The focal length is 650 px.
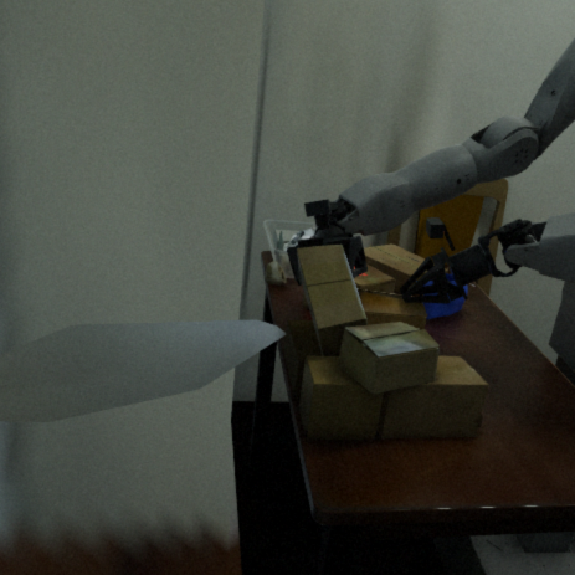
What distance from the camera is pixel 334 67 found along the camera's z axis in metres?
1.914

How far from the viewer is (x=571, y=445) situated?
985 millimetres

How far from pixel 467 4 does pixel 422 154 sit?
0.439 meters

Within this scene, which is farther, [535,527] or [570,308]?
[570,308]

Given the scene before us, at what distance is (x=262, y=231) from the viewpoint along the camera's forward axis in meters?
2.075

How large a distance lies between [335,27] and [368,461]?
1.377 metres

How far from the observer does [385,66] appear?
6.322ft

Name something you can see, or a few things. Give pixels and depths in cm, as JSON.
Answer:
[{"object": "small open brown box", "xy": [368, 359], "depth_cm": 88.9}, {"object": "tilted brown box", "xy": [327, 299], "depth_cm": 98.6}]

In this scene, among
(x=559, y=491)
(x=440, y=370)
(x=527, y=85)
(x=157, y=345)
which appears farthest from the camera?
(x=527, y=85)

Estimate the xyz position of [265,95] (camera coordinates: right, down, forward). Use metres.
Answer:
(-0.059, -0.549, 1.923)

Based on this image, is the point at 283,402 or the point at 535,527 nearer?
the point at 535,527

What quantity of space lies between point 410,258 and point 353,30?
0.713 meters

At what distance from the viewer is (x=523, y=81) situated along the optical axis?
1.984m

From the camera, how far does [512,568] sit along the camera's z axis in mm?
1420

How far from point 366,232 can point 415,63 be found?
873 millimetres

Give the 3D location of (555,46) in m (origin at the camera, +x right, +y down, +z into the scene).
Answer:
(0.820, -0.736, 1.955)

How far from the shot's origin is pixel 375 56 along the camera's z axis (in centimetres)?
191.4

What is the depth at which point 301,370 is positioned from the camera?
1.024 metres
